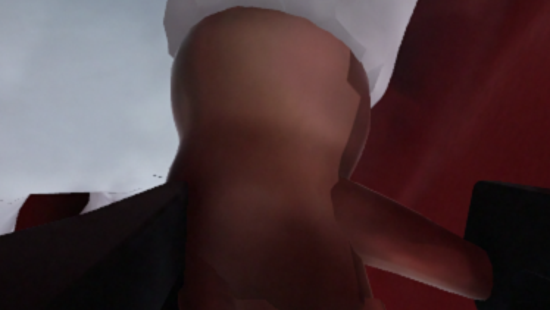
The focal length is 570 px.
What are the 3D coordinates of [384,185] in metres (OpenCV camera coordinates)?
(0.059, 0.017, 0.319)

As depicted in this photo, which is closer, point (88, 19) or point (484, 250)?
point (484, 250)

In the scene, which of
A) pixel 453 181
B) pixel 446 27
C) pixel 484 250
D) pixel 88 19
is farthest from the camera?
pixel 453 181

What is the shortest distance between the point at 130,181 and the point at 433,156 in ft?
0.513

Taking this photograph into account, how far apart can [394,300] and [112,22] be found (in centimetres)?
24.3

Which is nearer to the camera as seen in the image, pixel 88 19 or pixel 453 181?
pixel 88 19

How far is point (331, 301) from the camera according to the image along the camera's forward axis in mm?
76

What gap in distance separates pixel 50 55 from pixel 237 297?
0.115m

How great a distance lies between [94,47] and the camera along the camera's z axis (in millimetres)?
161

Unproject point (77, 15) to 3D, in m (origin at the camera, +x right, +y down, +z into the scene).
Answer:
(-0.055, -0.039, 0.153)

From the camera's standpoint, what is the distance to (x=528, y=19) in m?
0.227

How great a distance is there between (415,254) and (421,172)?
224 millimetres

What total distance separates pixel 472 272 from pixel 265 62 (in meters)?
0.041

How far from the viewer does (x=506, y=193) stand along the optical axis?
0.253 feet

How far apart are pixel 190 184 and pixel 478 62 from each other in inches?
8.05

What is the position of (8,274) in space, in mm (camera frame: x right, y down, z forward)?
(-14, 6, 29)

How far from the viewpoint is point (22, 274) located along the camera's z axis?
0.029m

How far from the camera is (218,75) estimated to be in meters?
0.085

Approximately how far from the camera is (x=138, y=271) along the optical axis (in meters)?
0.042

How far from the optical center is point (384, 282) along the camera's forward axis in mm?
341

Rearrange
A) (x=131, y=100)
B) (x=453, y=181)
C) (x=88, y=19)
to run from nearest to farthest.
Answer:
(x=88, y=19)
(x=131, y=100)
(x=453, y=181)

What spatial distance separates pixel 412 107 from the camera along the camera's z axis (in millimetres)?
285

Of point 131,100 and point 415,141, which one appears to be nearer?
point 131,100
